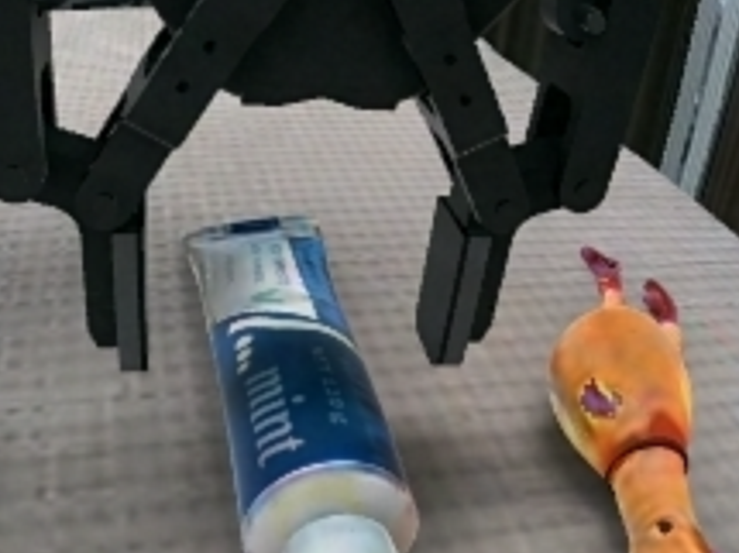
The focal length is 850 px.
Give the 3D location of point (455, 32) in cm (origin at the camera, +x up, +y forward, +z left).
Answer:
(4.7, 15.6, -1.6)

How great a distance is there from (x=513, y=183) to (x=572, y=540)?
8.8cm

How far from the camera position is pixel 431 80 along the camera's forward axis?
160 millimetres

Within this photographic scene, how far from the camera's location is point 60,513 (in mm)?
184

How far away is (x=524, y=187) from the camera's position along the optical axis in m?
0.182

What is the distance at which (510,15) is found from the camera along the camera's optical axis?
865mm

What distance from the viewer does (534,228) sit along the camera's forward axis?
35.8cm

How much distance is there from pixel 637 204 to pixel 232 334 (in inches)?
10.08

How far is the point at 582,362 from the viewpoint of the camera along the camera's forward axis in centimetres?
21.5

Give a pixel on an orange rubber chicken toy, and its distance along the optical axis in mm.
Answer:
(627, 358), 210 mm

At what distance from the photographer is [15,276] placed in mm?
277

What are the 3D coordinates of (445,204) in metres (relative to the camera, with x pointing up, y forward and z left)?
(0.017, 0.201, -0.018)

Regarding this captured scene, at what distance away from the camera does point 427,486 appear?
20.9 cm

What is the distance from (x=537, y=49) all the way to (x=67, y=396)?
746mm
